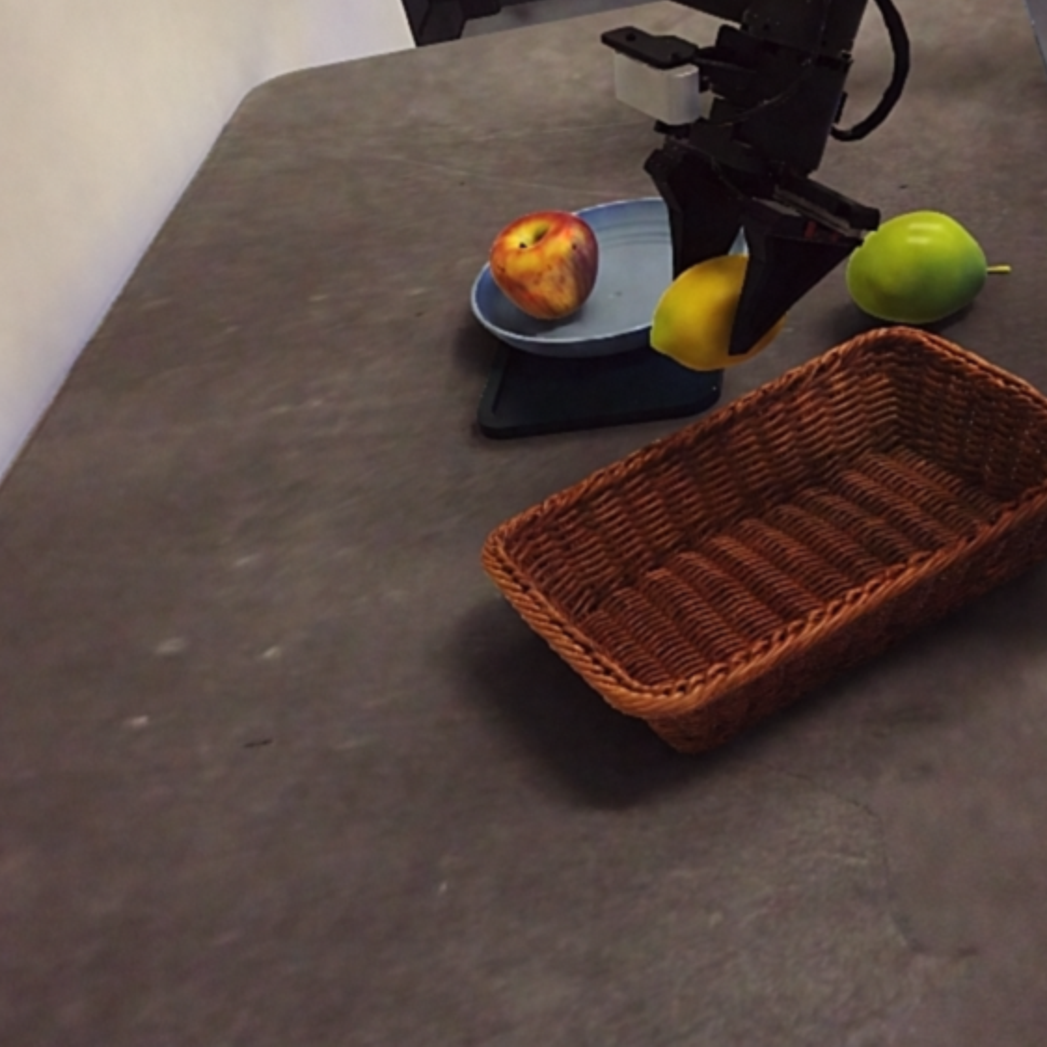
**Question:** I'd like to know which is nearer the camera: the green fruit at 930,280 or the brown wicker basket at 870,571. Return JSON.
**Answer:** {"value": "brown wicker basket"}

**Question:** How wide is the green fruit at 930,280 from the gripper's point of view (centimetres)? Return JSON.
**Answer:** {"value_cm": 7.9}

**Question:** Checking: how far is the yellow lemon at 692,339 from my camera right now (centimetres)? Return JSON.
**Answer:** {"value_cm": 89.2}

